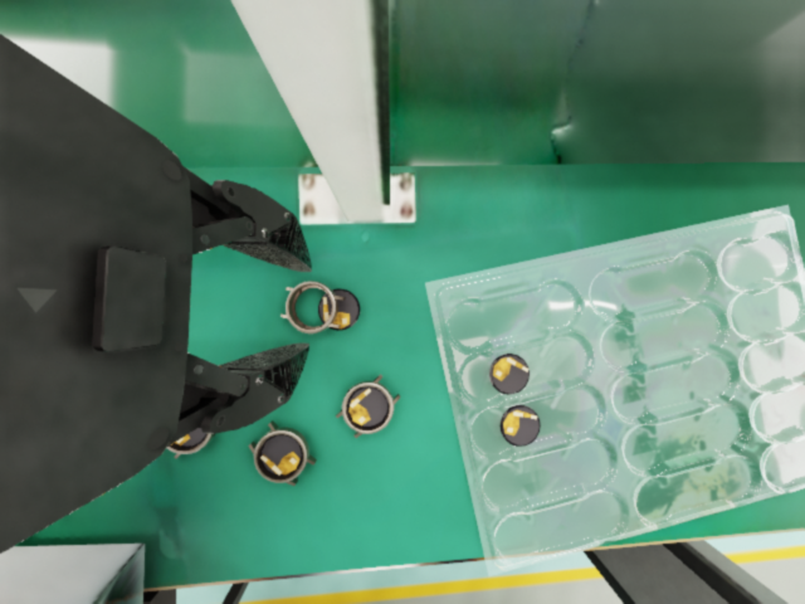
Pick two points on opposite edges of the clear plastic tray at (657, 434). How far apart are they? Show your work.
True size: about 26.8 cm
Edge pixels: (607, 243), (668, 527)
Apparent size = sqrt((668 - 607)^2 + (527 - 243)^2) = 290 px
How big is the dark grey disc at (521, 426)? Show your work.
True size: about 3.6 cm
Edge pixels: (505, 410), (534, 439)
Apparent size = sqrt((534 - 505)^2 + (439 - 410)^2) = 41 px
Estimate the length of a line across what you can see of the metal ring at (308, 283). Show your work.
True size: about 4.6 cm
Edge pixels: (285, 302), (338, 312)
Apparent size = sqrt((338 - 285)^2 + (312 - 302)^2) = 54 px
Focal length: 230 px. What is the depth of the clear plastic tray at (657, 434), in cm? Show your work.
Distance from the camera = focal length * true size / apparent size = 230 * 26.8 / 290 = 21.3 cm
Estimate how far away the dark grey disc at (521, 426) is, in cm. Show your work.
Distance from the camera = focal length * true size / apparent size = 230 * 3.6 / 41 = 20.2 cm
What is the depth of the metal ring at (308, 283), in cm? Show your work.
Distance from the camera = focal length * true size / apparent size = 230 * 4.6 / 54 = 19.6 cm
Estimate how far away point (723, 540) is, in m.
1.02
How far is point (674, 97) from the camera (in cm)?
22.6
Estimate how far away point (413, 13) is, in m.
0.21
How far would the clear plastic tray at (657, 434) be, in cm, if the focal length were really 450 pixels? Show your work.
Distance from the camera = focal length * true size / apparent size = 450 * 26.8 / 290 = 41.6 cm
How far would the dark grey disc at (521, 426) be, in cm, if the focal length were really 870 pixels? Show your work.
Distance from the camera = focal length * true size / apparent size = 870 * 3.6 / 41 = 76.4 cm
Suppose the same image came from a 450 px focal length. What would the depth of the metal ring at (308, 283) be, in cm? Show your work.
Distance from the camera = focal length * true size / apparent size = 450 * 4.6 / 54 = 38.3 cm
